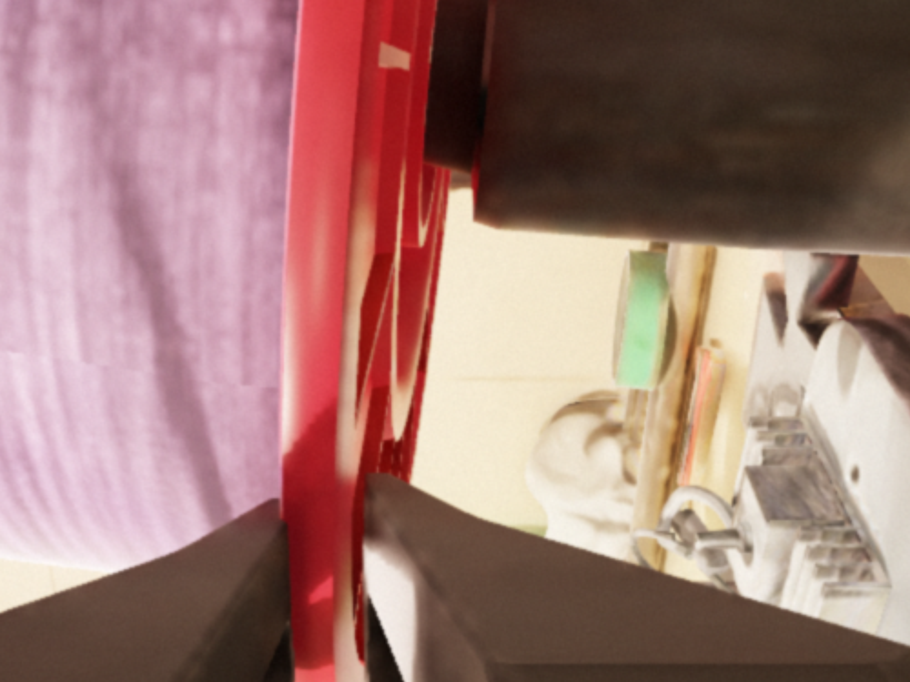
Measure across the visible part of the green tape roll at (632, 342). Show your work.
Physical size ~ 8.5 cm
Edges: (633, 388), (648, 251)
Size in the image = sqrt((648 - 633)**2 + (388 - 251)**2) = 138 px
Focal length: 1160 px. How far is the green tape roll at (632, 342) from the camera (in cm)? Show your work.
Depth = focal length * physical size / size in the image = 1160 * 8.5 / 138 = 71.4 cm
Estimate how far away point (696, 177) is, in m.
0.160
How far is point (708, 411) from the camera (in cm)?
67.1
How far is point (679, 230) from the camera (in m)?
0.171
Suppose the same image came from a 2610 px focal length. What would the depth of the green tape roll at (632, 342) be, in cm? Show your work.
Depth = focal length * physical size / size in the image = 2610 * 8.5 / 138 = 160.8 cm
